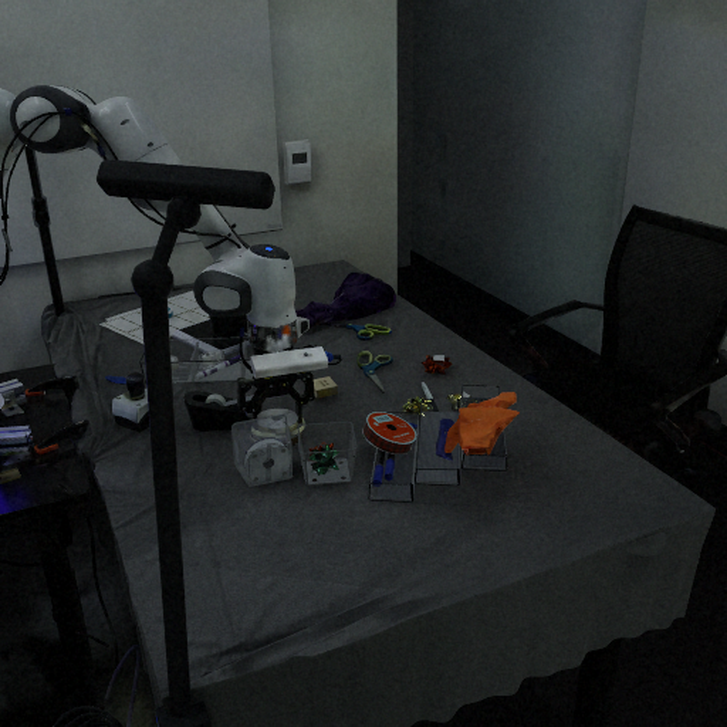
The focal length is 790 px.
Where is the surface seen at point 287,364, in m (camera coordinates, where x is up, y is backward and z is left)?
(-0.001, -1.369, 0.132)

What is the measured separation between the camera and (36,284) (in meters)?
2.191

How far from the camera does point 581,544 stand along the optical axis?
122.9cm

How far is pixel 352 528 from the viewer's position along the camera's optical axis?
4.182ft

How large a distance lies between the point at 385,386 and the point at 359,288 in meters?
0.452

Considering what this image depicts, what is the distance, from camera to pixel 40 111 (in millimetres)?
1225

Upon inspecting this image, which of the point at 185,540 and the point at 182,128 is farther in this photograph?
the point at 182,128

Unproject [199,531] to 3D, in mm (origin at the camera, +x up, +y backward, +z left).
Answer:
(-272, -1274, 265)

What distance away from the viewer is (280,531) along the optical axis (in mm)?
1271

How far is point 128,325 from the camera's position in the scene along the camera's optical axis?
6.774 feet

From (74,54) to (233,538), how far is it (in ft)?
4.642

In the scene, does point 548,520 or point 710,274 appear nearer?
point 548,520

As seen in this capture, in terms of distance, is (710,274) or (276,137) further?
(276,137)

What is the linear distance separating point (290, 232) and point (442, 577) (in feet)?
4.953

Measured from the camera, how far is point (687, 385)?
1945 millimetres

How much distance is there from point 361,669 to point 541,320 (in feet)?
4.882

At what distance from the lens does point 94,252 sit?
222.0 centimetres
